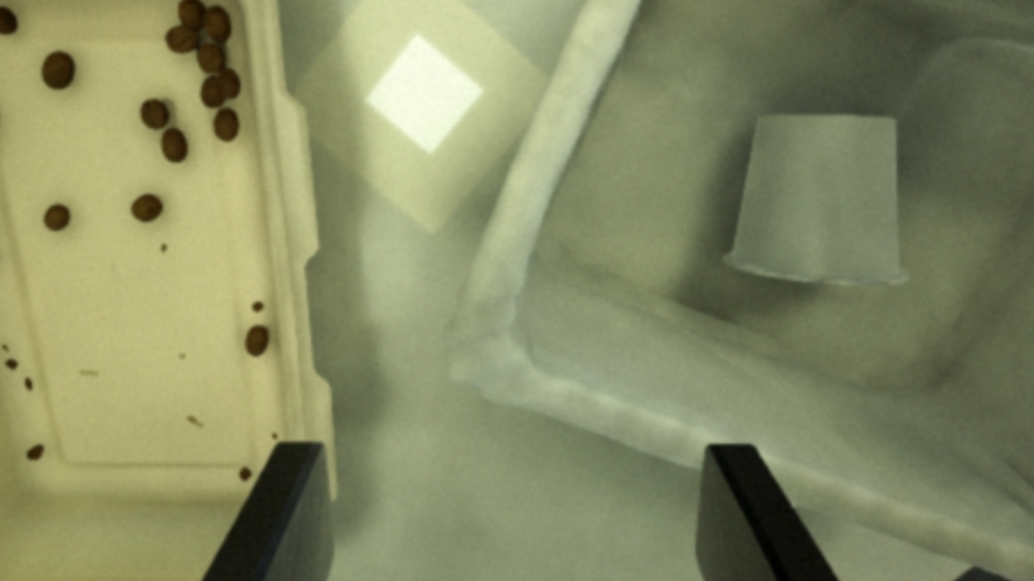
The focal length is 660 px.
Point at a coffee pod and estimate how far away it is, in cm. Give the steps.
Pixel: (801, 177)
Opposite edges: (815, 114), (815, 283)
Size in the image = 283 - 114 = 169 px
Actual size ≈ 4.5 cm
Distance from the camera = focal length · actual size / size in the image = 660 · 4.5 / 169 = 17.6 cm
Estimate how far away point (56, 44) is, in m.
0.22
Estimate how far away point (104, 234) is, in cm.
23.4
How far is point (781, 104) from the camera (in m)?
0.21
